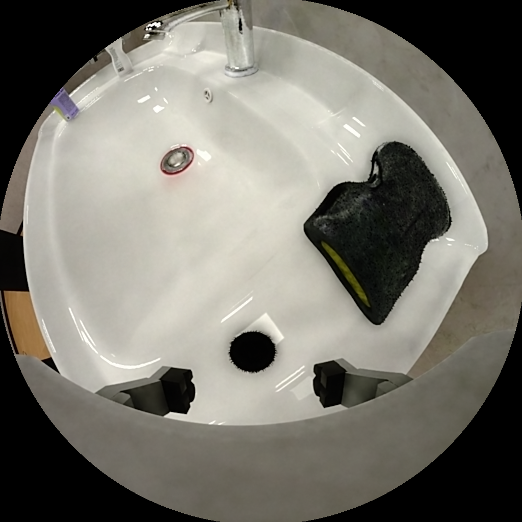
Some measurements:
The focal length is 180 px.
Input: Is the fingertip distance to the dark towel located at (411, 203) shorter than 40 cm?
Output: yes
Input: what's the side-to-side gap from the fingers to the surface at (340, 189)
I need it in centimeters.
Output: 6.7 cm to the right
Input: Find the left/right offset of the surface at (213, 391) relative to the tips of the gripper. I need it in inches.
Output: 1.3 in to the left
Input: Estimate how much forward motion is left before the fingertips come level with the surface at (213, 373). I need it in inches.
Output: 2.1 in
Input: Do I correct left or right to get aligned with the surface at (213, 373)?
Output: left
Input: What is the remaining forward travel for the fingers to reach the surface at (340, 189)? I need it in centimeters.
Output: 3.3 cm
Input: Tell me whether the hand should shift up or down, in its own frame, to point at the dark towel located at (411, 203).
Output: up
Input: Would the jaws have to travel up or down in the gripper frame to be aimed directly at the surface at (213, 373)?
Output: down
